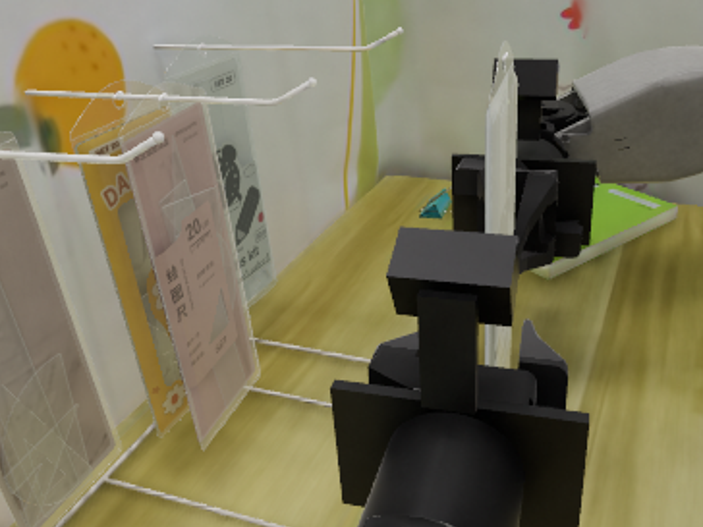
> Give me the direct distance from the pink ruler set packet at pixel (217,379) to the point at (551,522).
About 268 millimeters.
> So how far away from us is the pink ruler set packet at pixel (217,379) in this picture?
About 487 millimeters.
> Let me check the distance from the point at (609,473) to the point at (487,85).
About 546 millimeters.
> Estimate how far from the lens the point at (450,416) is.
About 271 millimeters.
